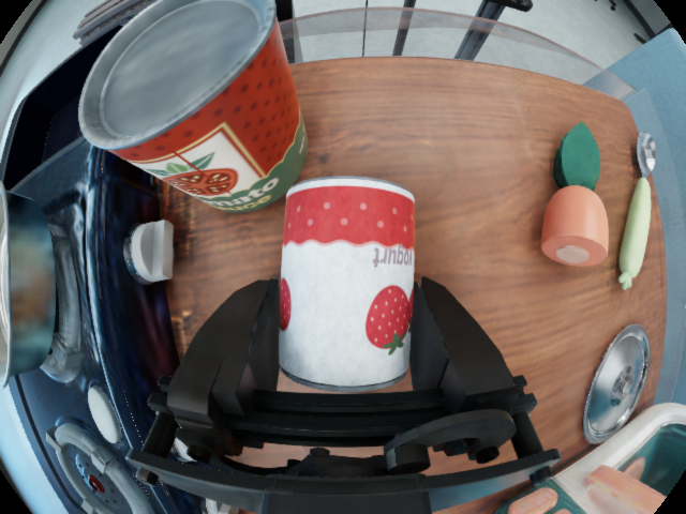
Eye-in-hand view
The end effector reaches the spoon with its fingertips after moving 19.4 cm right, 1.6 cm up and 2.9 cm forward.
Counting only the direction the gripper points, the stove knob seen at (154, 251) is ahead of the jaw tips by 1.7 cm.
Seen from the wrist camera, the stove knob seen at (154, 251) is offset from the fingertips by 8.5 cm left.
As shown by the wrist cam, the gripper reaches the stove knob seen at (154, 251) in aim by moving up.
